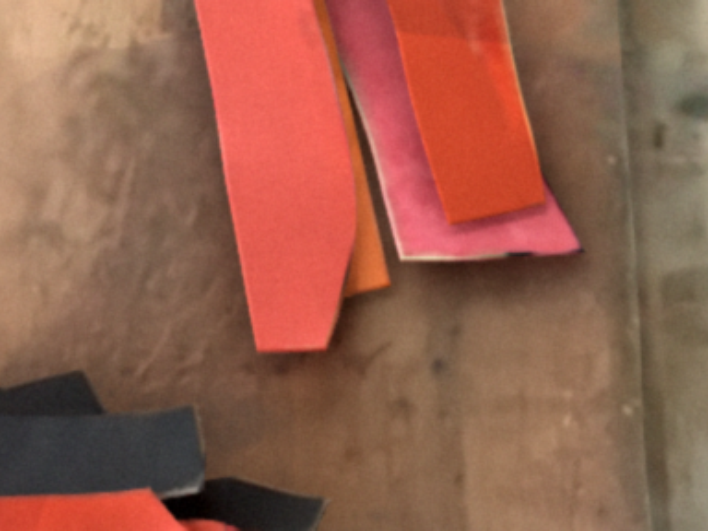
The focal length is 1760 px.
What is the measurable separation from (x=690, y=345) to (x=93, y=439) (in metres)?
0.18

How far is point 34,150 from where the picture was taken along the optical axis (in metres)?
0.52

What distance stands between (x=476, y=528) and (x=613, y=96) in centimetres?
14.4

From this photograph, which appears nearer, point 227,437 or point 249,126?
point 227,437

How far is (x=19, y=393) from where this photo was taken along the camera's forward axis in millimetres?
447

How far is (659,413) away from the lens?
496mm

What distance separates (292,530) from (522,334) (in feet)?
0.34

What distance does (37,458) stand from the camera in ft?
1.41

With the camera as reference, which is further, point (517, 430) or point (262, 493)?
point (517, 430)

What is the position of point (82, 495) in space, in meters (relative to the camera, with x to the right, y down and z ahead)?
(-0.064, 0.054, 0.417)

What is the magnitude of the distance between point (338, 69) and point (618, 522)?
159 millimetres

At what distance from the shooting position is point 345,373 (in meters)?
0.48

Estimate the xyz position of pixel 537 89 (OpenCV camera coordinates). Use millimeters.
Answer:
(55, -53, 528)

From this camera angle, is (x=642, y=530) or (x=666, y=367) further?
(x=666, y=367)

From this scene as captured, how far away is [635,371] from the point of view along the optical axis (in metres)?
0.48

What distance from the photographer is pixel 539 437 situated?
1.555 feet

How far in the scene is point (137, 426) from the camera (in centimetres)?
43.5
